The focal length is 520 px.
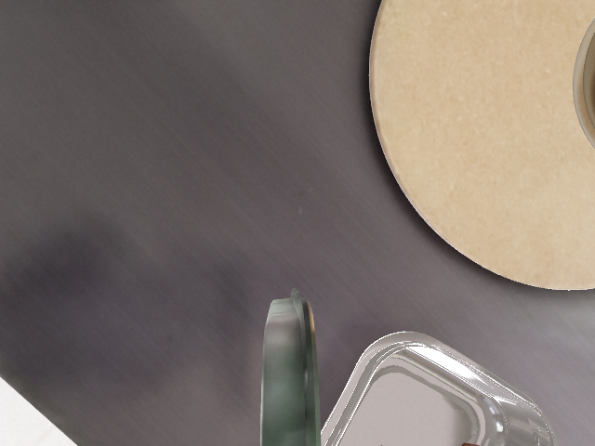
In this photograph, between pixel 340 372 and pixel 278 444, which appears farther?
pixel 340 372

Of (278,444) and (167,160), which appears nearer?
(278,444)

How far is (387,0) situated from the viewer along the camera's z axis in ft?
0.72

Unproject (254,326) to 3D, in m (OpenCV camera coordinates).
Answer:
(-0.018, 0.043, 0.216)

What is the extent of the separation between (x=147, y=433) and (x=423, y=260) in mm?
135

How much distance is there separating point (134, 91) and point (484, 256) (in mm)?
162

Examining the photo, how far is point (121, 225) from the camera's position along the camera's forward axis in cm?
20.8

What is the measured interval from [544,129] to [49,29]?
0.693 feet

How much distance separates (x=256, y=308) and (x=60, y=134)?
10.4cm

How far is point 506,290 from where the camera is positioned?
235 millimetres

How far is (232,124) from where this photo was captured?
0.22 metres

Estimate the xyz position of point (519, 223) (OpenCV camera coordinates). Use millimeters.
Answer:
(96, 0, 227)

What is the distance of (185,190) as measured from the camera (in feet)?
0.70

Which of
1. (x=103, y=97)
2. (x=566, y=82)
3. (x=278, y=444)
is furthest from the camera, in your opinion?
(x=566, y=82)

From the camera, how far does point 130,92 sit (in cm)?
21.1

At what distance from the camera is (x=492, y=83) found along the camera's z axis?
0.744ft

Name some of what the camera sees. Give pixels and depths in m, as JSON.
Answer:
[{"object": "green rounded rectangular slab", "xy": [282, 381], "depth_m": 0.057}]

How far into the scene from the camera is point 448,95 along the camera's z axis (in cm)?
22.3
